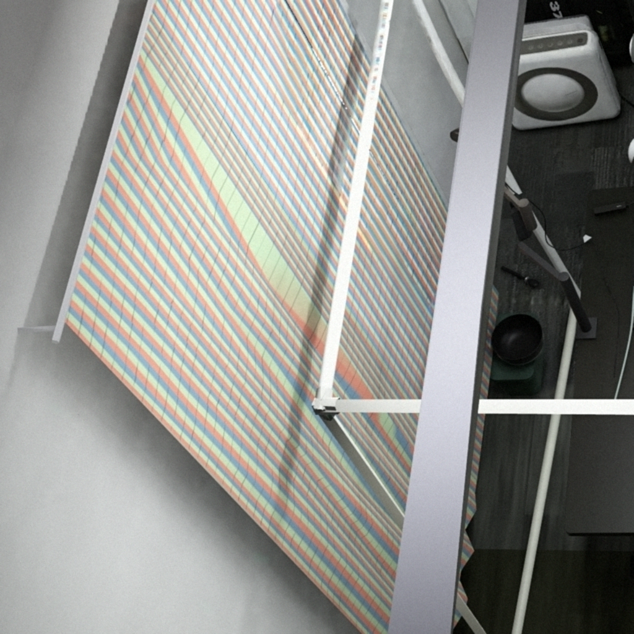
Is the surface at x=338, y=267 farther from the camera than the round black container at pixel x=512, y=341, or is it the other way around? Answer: round black container at pixel x=512, y=341
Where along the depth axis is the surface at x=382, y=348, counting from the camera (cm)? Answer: 440
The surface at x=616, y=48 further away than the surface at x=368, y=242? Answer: Yes
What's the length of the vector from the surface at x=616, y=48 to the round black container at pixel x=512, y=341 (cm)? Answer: 136
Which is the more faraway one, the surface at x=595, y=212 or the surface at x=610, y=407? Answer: surface at x=595, y=212
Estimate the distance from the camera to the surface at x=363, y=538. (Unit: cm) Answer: 422
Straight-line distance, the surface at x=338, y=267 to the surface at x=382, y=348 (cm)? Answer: 81
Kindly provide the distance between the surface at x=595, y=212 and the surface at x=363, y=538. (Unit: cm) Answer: 121
